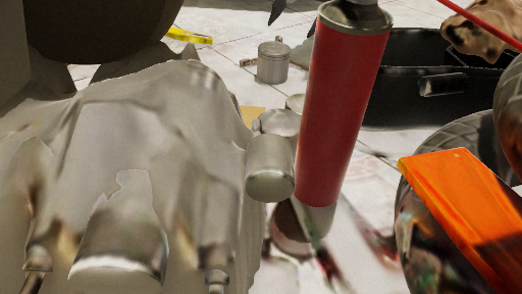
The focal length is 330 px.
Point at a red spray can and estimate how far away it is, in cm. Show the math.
Position in the image: (328, 103)
Endpoints: (304, 97), (366, 107)
Span in pixels = √((366 - 304)² + (107 - 97)²) = 63 px
Physical span ≈ 5.3 cm
Depth = focal length · physical span / span in pixels = 330 · 5.3 / 63 = 27.8 cm
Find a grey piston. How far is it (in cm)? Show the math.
Position in the image: (278, 60)
Endpoints: (271, 84), (275, 41)
Span in pixels = √((275 - 271)² + (84 - 41)²) = 43 px
Physical span ≈ 7.1 cm
Depth = focal length · physical span / span in pixels = 330 · 7.1 / 43 = 54.5 cm
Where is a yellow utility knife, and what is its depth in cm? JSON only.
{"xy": [176, 34], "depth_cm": 66.5}
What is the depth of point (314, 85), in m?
0.271
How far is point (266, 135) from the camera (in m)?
0.255
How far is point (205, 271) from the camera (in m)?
0.206
